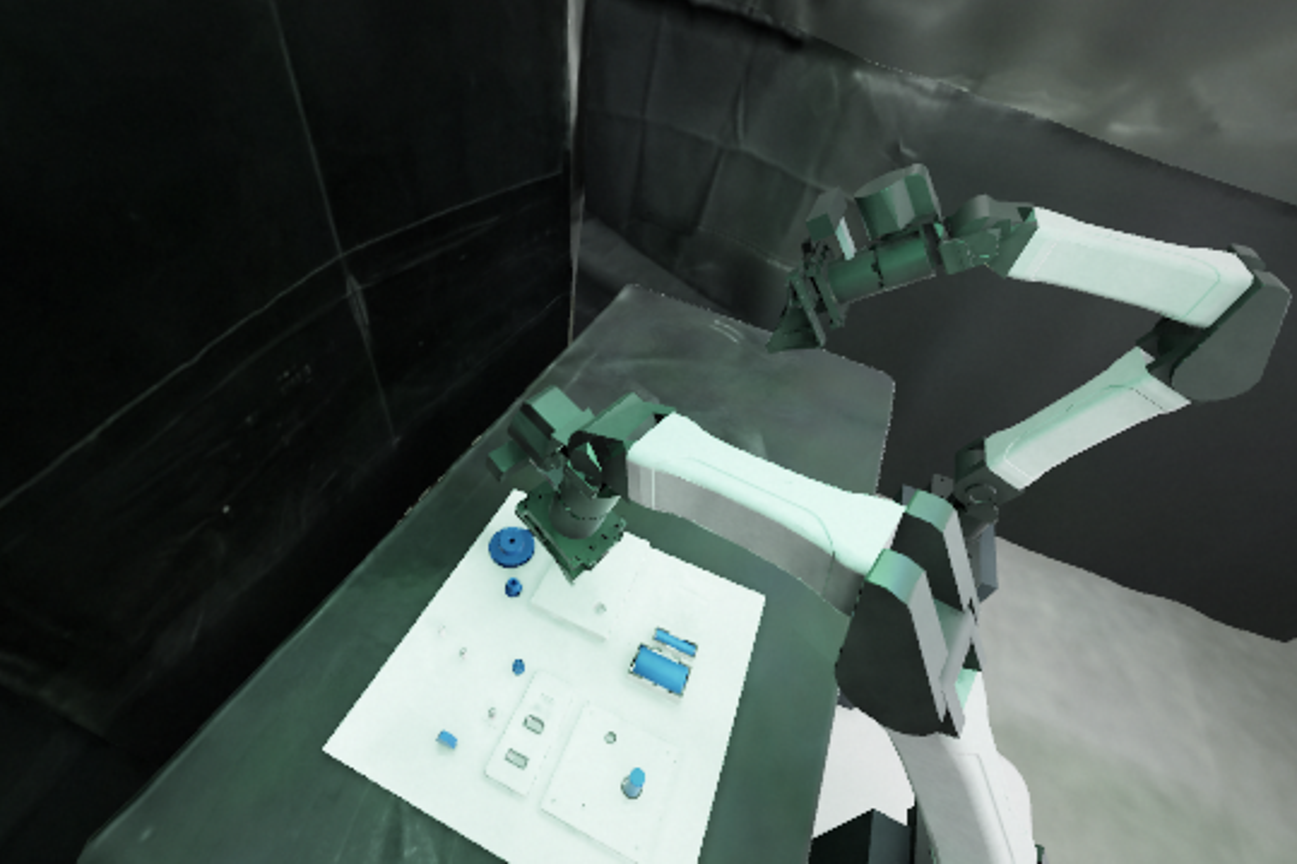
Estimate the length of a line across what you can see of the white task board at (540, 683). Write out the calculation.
Real size ~ 38.4 cm
Edge pixels: (414, 625), (721, 768)
Size in pixels = sqrt((721 - 414)**2 + (768 - 625)**2) = 339 px
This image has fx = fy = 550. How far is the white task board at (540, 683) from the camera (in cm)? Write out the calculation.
Distance = focal length * real size / size in pixels = 550 * 38.4 / 339 = 62.3 cm
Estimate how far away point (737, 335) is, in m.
1.171
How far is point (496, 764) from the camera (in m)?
0.568
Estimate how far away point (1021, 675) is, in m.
1.487
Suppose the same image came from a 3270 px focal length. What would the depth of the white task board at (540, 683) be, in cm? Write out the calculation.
Distance = focal length * real size / size in pixels = 3270 * 38.4 / 339 = 370.4 cm
